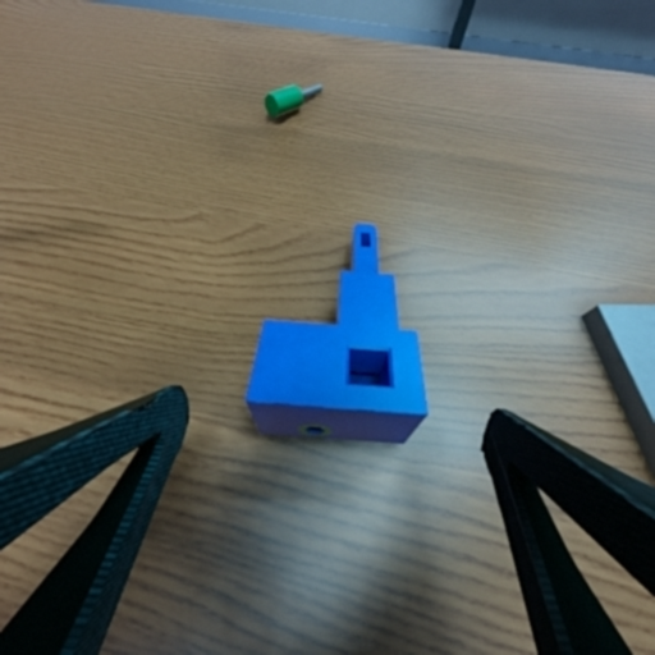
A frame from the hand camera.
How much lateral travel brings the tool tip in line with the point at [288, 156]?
Left: 4.1 centimeters

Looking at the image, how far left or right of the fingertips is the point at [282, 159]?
Left: 4.6 centimeters

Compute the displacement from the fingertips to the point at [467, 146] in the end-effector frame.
Right: 9.1 centimeters, up: 8.1 centimeters and forward: 20.4 centimeters

